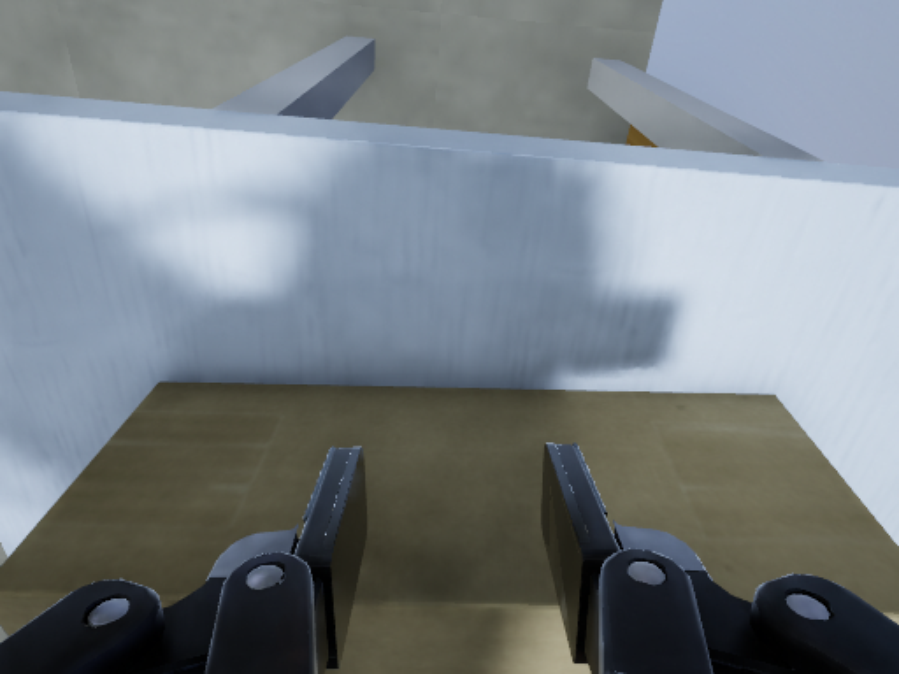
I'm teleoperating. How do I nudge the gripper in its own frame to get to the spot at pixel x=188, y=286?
Left 0.09 m, up 0.03 m and forward 0.07 m.
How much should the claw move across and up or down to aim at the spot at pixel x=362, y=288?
Left 0.03 m and up 0.03 m.
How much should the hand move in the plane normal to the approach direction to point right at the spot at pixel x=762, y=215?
Right 0.09 m and up 0.05 m.
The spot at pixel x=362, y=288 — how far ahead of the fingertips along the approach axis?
About 0.07 m.
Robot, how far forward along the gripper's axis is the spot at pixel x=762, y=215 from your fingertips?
About 0.06 m.
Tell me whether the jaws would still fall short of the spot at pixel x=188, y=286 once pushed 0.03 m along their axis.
Yep.
